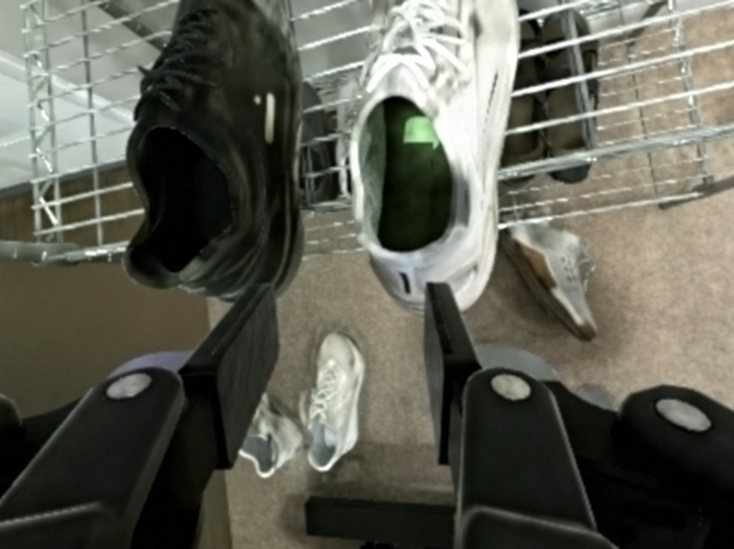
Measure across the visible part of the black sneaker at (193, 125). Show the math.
Actual span ≈ 12.4 cm
Opposite edges: (134, 124), (302, 129)
Span in pixels = sqrt((302 - 134)^2 + (129 - 124)^2) = 168 px
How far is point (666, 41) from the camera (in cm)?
79.0
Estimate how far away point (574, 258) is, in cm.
73.5
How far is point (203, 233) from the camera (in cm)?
31.4
